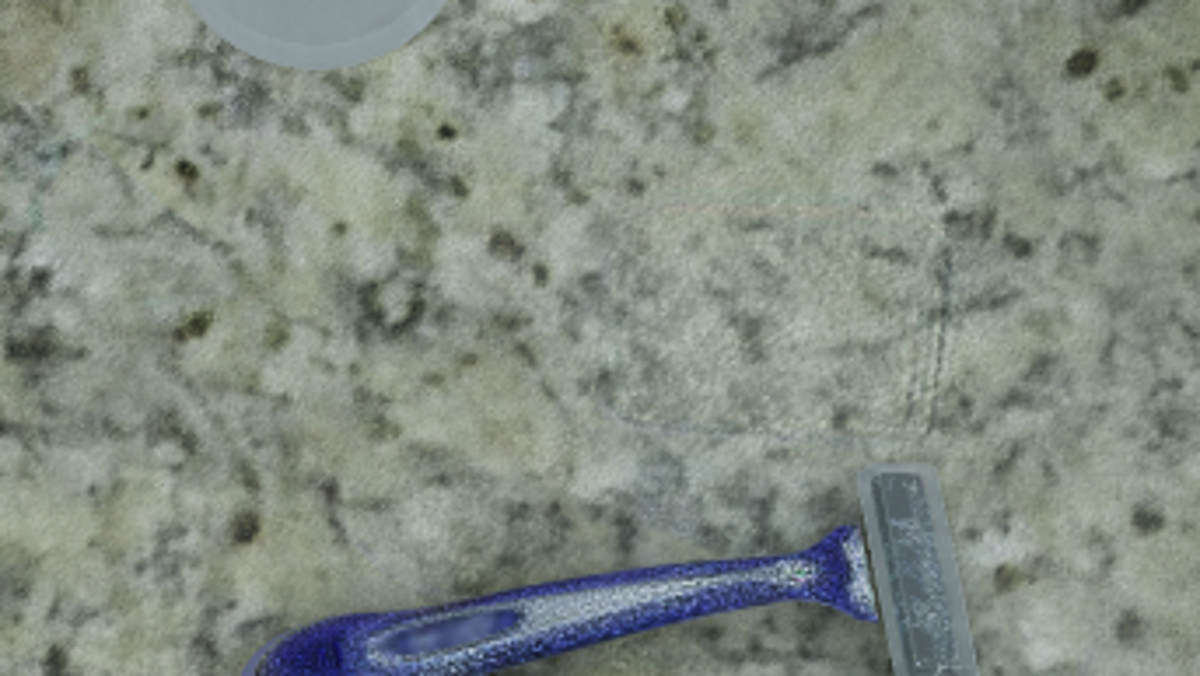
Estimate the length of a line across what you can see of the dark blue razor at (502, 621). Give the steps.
Physical size: about 11.1 cm
Edges: (252, 655), (866, 573)
Apparent size = sqrt((866 - 252)^2 + (655 - 573)^2) = 619 px
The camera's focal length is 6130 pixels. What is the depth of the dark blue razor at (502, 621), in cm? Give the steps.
Distance from the camera = focal length * physical size / apparent size = 6130 * 11.1 / 619 = 109.9 cm
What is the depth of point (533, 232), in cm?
113.6
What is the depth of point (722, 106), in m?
1.144
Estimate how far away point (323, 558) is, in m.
1.113
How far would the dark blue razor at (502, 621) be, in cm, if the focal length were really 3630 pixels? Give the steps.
Distance from the camera = focal length * physical size / apparent size = 3630 * 11.1 / 619 = 65.1 cm
